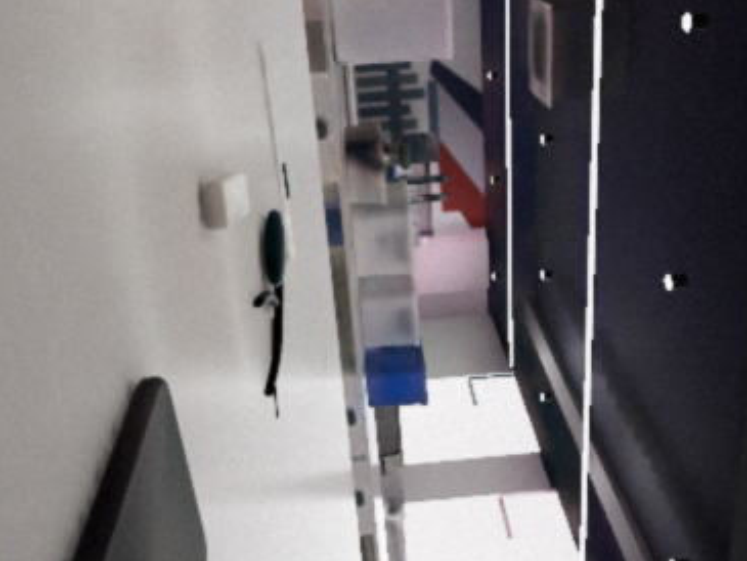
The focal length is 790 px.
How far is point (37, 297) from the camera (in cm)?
20.1
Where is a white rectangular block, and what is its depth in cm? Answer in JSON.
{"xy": [228, 189], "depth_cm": 41.0}
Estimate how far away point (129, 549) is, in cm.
22.6
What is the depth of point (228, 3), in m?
0.537
